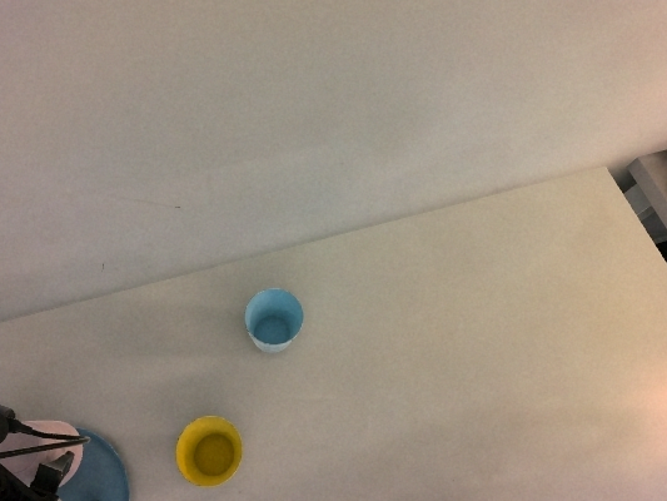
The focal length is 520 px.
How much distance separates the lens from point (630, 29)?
1.885ft

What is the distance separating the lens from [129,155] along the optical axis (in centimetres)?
47.3

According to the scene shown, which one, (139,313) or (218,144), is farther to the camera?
(139,313)

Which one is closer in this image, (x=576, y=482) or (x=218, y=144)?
(x=218, y=144)

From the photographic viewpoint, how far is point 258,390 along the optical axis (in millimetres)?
698

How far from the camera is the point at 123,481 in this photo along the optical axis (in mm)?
627

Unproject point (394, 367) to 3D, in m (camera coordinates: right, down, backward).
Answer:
(0.086, 0.165, -0.738)

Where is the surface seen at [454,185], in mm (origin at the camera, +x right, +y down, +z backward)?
(183, -98, -798)

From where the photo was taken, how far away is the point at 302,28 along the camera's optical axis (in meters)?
0.409

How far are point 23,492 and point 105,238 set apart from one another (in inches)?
10.67

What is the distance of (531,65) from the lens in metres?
0.571

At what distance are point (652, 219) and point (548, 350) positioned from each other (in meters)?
0.940

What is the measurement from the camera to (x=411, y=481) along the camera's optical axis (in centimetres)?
67.9

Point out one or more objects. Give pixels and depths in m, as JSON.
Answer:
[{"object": "blue cup", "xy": [267, 321], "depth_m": 0.736}, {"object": "yellow cup", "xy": [207, 466], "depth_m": 0.648}]

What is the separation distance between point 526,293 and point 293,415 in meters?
0.401

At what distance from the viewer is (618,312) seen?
82.4 cm

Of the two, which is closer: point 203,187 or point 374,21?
point 374,21

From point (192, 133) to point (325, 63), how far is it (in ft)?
0.451
